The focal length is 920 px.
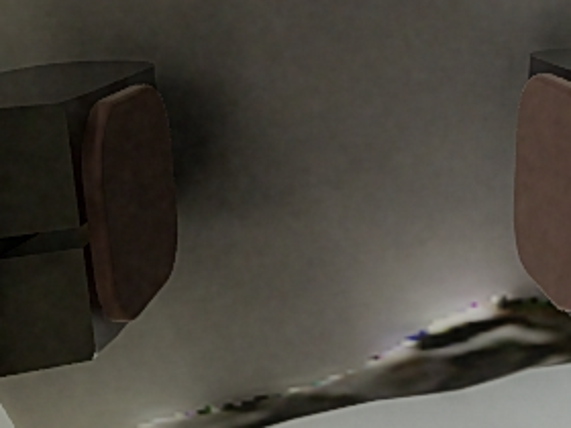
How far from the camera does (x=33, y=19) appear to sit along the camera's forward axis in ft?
0.53

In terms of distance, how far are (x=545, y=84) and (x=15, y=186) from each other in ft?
0.23

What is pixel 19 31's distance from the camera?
6.34 inches

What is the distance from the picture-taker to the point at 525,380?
206mm

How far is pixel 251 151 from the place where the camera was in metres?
0.17

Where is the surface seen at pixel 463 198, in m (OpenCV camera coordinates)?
(0.033, -0.003, 0.171)

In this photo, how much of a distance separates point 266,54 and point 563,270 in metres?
0.07

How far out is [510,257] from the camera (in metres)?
0.18

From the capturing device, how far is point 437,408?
0.21 m

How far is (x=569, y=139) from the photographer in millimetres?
117

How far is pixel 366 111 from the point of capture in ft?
0.54

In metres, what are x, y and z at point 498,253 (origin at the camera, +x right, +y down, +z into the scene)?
(0.041, 0.008, 0.176)

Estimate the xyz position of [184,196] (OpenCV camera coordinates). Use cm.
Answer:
(-1.8, -0.3, 17.3)

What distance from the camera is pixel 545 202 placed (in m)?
0.13
